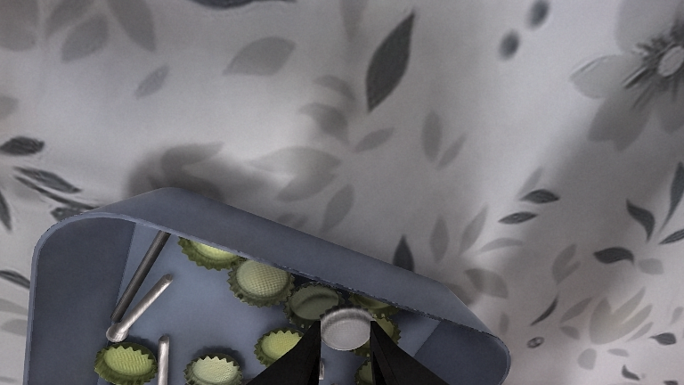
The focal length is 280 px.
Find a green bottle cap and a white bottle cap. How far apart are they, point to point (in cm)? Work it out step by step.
Green bottle cap: at (249, 289), depth ~ 14.2 cm
White bottle cap: at (353, 327), depth ~ 14.3 cm
Difference across the image ~ 5.6 cm
Depth difference = 14.3 - 14.2 = 0.1 cm
Straight-line distance = sqrt(difference across the image**2 + depth difference**2) = sqrt(5.6**2 + 0.1**2) = 5.6 cm
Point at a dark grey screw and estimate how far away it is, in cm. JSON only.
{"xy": [127, 299], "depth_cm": 13.5}
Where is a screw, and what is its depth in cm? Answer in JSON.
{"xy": [160, 356], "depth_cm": 15.1}
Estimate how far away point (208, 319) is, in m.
0.150
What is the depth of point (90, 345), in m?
0.136
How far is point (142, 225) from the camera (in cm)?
12.6
